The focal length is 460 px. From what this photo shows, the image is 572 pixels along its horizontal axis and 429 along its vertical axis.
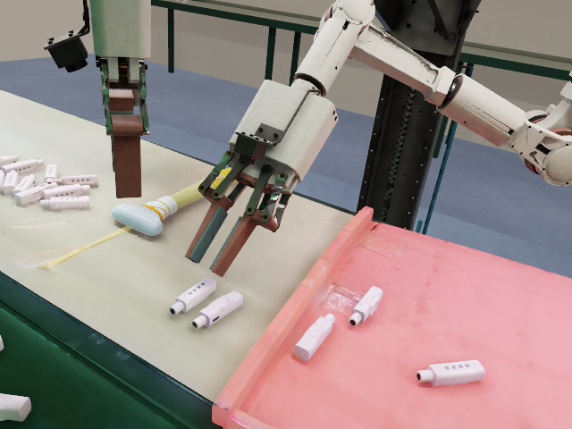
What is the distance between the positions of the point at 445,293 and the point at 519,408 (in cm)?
14.5

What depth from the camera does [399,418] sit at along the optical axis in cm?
34.1

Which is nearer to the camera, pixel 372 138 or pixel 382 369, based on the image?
pixel 382 369

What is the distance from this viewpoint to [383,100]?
101.8 centimetres

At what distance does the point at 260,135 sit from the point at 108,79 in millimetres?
154

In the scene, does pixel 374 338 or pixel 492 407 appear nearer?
pixel 492 407

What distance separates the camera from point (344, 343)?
40.5cm

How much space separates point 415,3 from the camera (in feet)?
2.918

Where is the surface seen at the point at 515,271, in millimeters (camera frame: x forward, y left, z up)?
(545, -270, -67)

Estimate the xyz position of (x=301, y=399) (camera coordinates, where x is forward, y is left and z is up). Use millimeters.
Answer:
(346, -12, -139)

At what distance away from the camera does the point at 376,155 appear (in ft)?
3.562

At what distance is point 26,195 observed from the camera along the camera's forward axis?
0.581 m

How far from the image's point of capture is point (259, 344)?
1.213 ft

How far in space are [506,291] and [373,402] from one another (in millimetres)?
239

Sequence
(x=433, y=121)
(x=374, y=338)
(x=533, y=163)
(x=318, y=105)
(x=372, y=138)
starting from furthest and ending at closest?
1. (x=372, y=138)
2. (x=433, y=121)
3. (x=533, y=163)
4. (x=318, y=105)
5. (x=374, y=338)

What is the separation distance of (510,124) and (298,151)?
0.297 metres

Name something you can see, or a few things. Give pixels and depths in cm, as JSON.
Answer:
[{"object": "yellow tape strip", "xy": [50, 266], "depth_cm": 47.7}, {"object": "pale lavender component", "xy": [319, 332], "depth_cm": 39.3}]

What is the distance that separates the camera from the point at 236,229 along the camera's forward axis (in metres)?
0.449
